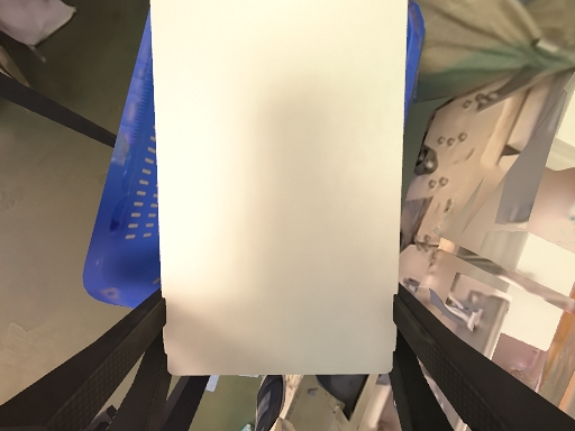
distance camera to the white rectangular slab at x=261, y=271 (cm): 8.5
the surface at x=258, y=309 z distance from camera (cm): 8.7
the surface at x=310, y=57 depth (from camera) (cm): 8.0
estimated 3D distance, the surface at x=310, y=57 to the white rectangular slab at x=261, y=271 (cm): 7.3
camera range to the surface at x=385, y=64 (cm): 8.0
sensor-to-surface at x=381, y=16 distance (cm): 7.9
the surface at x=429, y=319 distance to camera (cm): 7.4
